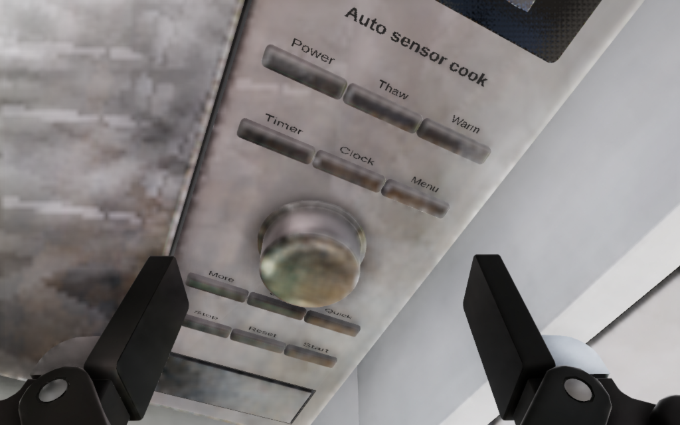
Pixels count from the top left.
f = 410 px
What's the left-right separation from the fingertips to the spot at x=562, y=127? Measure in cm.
9.8 cm to the right
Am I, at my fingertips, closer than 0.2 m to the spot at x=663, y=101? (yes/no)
yes
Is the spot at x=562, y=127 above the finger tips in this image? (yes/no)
yes
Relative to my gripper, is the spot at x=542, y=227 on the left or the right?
right
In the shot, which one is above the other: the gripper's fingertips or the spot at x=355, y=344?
the gripper's fingertips
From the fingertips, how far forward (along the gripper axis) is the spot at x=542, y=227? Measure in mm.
29 mm
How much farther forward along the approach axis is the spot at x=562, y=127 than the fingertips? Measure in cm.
6.0 cm
